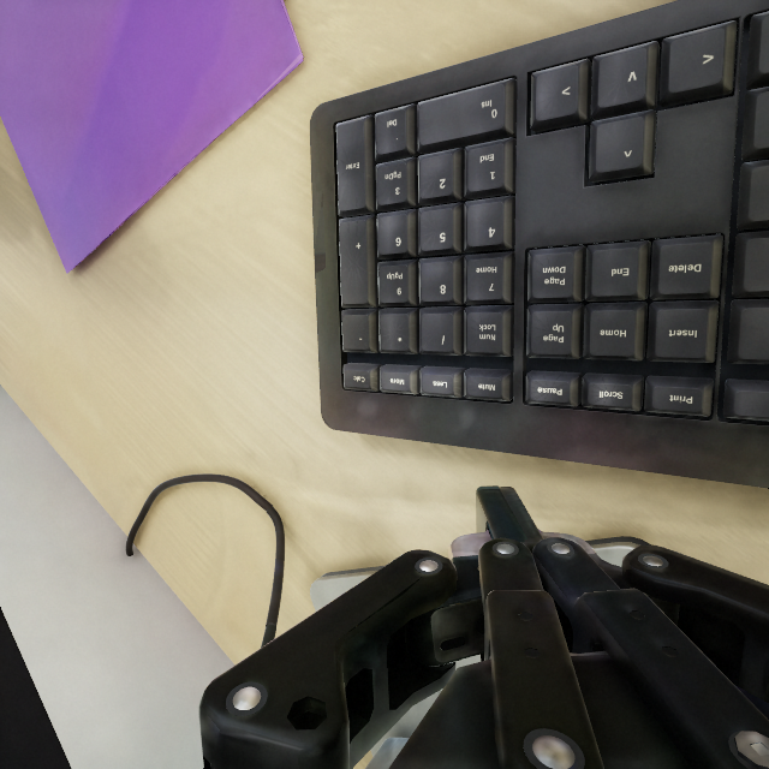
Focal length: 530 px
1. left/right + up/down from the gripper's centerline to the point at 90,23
Left by 7.9 in, up by 8.3 in.
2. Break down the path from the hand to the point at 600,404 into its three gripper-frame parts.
Right by 1.4 in, up by 1.3 in, forward by 0.5 in.
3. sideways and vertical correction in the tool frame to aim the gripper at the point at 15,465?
Left by 13.4 in, down by 3.2 in.
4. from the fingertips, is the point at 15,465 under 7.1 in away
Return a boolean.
False
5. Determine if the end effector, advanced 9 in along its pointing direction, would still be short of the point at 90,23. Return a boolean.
False
